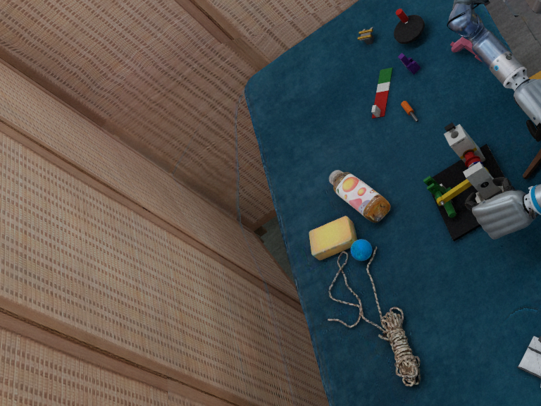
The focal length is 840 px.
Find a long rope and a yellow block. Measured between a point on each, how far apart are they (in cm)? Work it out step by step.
Long rope: pixel (363, 316), depth ~ 183.7 cm
Yellow block: pixel (337, 237), depth ~ 195.7 cm
Difference across the image ~ 17.6 cm
Depth difference = 195.7 - 183.7 = 12.0 cm
Total distance = sqrt(difference across the image**2 + depth difference**2) = sqrt(17.6**2 + 12.0**2) = 21.3 cm
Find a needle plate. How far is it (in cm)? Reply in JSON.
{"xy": [535, 353], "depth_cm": 159.4}
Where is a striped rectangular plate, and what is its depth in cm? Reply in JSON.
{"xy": [378, 112], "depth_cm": 209.2}
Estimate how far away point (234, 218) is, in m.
3.006
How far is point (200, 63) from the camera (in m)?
2.499
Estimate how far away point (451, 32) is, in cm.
208.8
